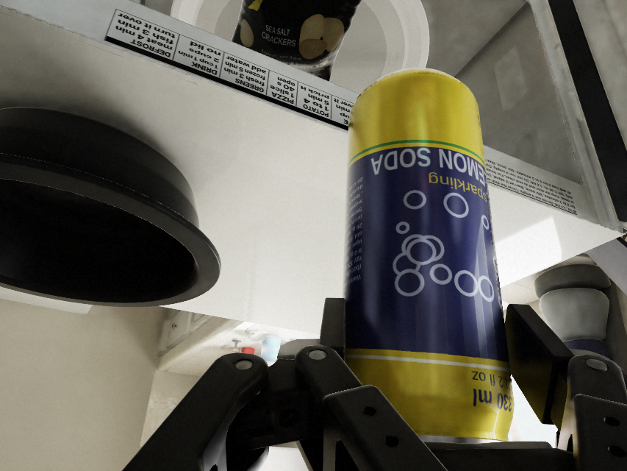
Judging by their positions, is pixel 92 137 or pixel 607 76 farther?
pixel 607 76

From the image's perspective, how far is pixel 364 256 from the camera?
162 millimetres

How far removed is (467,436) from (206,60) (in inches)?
8.00

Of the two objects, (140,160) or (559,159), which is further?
(559,159)

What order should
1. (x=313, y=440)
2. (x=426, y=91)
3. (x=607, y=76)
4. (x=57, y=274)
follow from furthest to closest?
(x=607, y=76)
(x=57, y=274)
(x=426, y=91)
(x=313, y=440)

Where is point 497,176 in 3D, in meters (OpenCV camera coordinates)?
(0.122, -0.039, 0.301)

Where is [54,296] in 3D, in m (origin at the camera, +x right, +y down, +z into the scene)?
(-0.188, 0.044, 0.334)

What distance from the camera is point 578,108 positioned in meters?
0.397

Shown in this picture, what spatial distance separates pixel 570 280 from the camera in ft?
3.442

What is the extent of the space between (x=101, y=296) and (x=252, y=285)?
0.145 m

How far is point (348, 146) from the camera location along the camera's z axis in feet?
0.657

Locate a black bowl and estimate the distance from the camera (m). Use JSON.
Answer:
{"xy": [115, 249], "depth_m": 0.349}

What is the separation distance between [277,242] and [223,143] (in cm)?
12.1

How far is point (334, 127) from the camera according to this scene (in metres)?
0.247

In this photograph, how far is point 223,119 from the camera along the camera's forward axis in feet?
0.803

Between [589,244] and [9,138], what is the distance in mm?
383

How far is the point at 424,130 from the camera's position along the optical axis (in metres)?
0.172

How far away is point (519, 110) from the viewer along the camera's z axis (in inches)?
16.82

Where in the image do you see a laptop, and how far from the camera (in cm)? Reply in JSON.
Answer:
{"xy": [616, 262], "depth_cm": 69.2}
